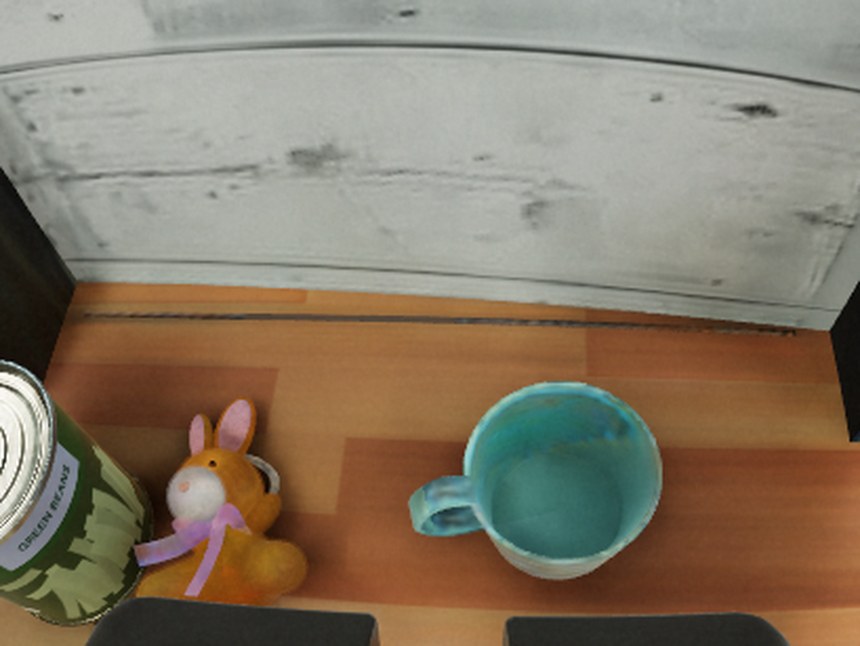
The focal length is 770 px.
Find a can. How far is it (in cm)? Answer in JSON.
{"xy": [62, 535], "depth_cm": 20.2}
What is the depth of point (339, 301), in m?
0.31
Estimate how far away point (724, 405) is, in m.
0.28
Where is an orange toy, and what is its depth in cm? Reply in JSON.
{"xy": [211, 501], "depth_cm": 22.8}
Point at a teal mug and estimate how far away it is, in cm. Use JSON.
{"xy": [583, 459], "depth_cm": 26.2}
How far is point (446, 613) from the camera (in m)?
0.24
